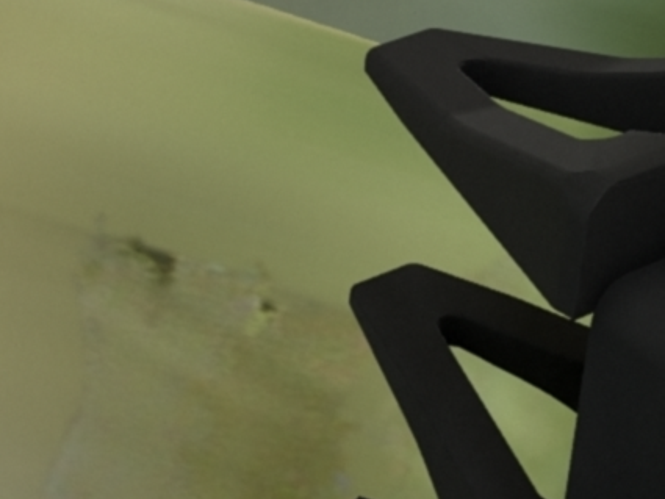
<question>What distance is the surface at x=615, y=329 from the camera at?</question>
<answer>~19.6 in</answer>
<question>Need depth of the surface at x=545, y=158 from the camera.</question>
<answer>~19.8 in</answer>
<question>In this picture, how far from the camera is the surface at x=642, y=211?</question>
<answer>~19.6 in</answer>
